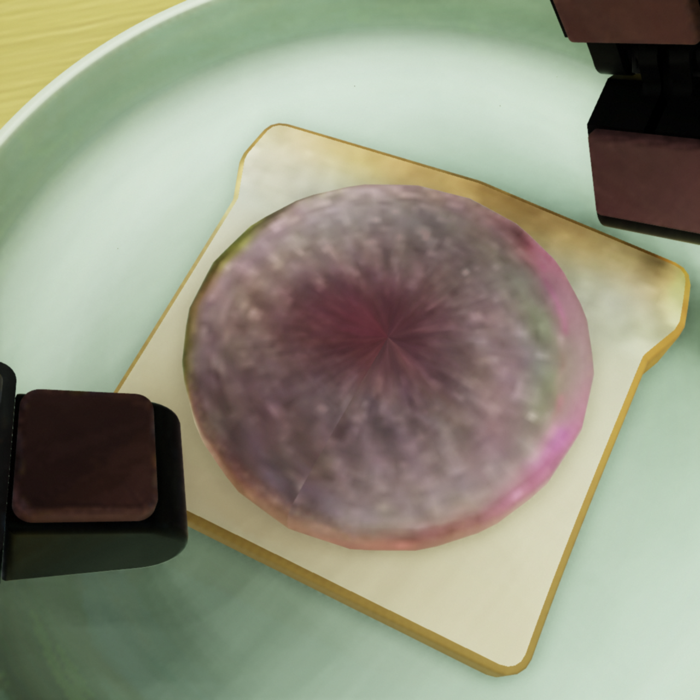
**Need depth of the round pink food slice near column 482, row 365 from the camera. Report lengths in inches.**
I'd estimate 6.1 in.

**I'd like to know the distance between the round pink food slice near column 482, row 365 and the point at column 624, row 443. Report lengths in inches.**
About 1.7 in apart.

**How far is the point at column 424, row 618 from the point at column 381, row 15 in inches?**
I'd say 6.1 in.

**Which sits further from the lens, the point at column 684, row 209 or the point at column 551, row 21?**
The point at column 551, row 21, it's more distant.

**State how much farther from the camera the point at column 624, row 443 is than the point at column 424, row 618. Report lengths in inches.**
Something like 1.1 in.

